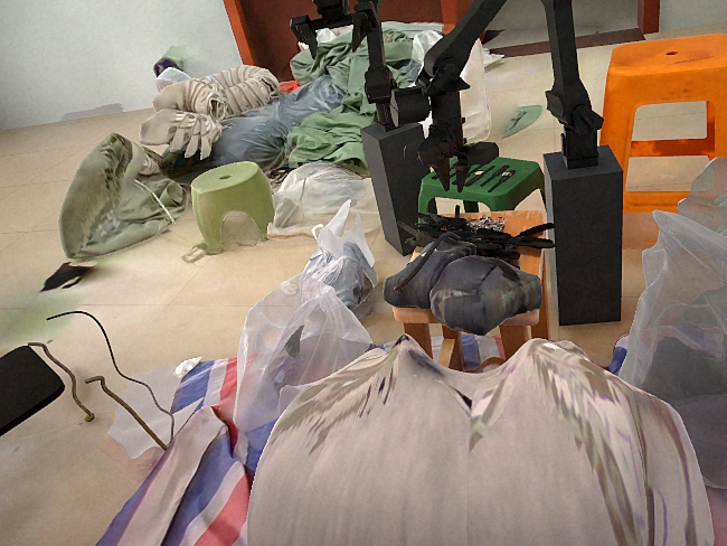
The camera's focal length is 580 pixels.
Hey, which is nearer the camera, the olive cloth at column 121, row 179 or pixel column 622, row 358?
Closer: pixel column 622, row 358
From where this photo was taken, how far away is the orange plastic stool at column 681, row 59 (meters)?
About 1.36 metres.
Of the green plastic stool at column 255, row 189 and the plastic bag at column 345, row 274, which lies nearer to the camera?
It looks like the plastic bag is nearer.
What distance is there between the green plastic stool at column 255, row 189 and the olive cloth at column 121, row 179 (meters)?
My estimate is 0.70 metres.
